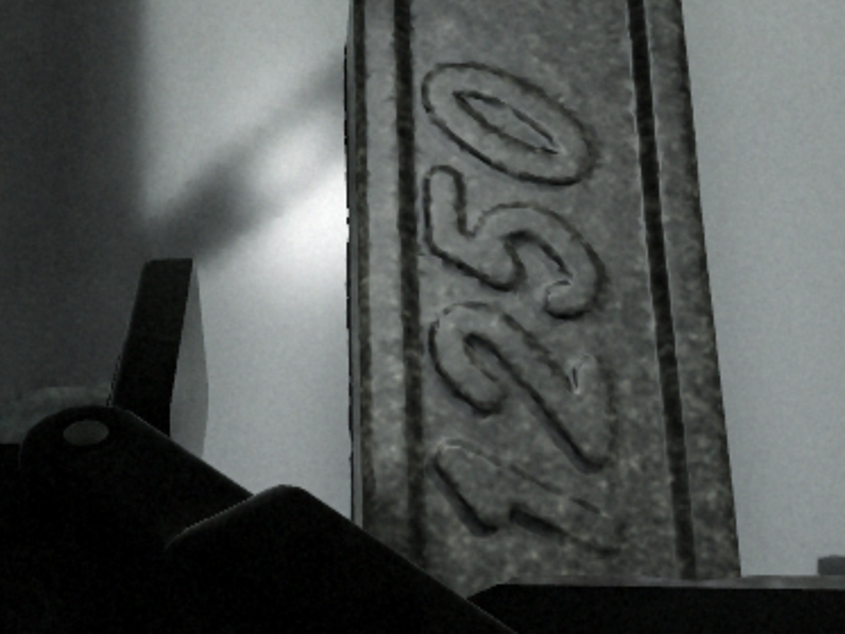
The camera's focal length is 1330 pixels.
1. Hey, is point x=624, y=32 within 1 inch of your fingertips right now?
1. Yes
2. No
2. No
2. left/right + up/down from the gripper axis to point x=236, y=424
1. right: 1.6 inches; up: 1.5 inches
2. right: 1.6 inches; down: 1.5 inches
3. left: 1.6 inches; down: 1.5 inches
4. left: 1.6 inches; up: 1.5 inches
3. left: 1.6 inches; down: 1.5 inches
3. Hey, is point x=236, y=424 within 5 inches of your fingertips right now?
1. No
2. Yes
2. Yes
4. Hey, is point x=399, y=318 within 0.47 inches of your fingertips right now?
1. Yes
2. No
2. No
